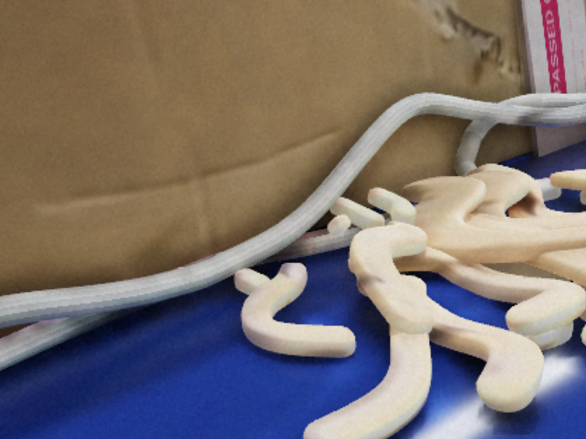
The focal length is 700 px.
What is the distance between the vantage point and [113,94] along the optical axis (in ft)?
0.661

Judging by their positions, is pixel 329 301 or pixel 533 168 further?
pixel 533 168

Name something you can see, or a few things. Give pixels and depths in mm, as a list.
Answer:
- beige hook [546,318]: 169 mm

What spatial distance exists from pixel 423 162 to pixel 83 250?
0.477ft

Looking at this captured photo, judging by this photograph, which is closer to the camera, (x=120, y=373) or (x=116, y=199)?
(x=120, y=373)

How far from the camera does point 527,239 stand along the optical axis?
7.92 inches

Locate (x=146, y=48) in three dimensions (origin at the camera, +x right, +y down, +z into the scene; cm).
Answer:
(-4.4, -5.1, 20.6)

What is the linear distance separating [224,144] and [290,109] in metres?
0.029

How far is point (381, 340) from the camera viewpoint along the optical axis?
0.595 feet

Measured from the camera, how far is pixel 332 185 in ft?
0.783

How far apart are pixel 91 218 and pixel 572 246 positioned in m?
0.135

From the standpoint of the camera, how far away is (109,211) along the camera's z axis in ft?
0.670

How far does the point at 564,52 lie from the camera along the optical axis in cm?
32.7

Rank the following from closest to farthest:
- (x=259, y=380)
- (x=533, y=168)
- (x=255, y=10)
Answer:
(x=259, y=380), (x=255, y=10), (x=533, y=168)

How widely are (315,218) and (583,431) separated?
0.110 meters

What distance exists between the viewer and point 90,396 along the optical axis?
0.164m

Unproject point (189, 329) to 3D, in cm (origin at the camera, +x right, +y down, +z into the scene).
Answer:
(-2.9, 3.1, 19.3)

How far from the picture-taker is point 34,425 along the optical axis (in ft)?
0.506
